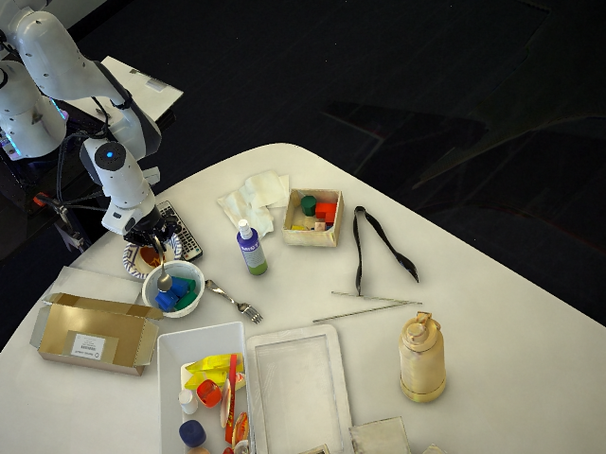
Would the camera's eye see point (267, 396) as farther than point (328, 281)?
No

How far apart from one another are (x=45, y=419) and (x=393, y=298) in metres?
0.855

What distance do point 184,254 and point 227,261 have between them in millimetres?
111

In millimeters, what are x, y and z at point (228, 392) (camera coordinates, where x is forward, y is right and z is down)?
(2101, -166, 371)

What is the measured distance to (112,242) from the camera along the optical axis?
2.446m

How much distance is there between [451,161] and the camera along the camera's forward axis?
11.069 ft

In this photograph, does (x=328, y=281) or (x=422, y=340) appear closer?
(x=422, y=340)

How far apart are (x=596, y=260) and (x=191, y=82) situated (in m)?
1.741

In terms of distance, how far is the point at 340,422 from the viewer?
2042 millimetres

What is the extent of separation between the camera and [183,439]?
80.19 inches

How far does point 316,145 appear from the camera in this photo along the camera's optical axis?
3.515 metres

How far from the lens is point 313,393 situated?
2096mm

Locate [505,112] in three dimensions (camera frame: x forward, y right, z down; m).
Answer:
(3.469, 0.746, -0.425)

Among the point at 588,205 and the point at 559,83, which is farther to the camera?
the point at 559,83

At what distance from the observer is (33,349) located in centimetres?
229.1

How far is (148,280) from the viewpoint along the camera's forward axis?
7.493ft

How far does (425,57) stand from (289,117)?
1.949ft
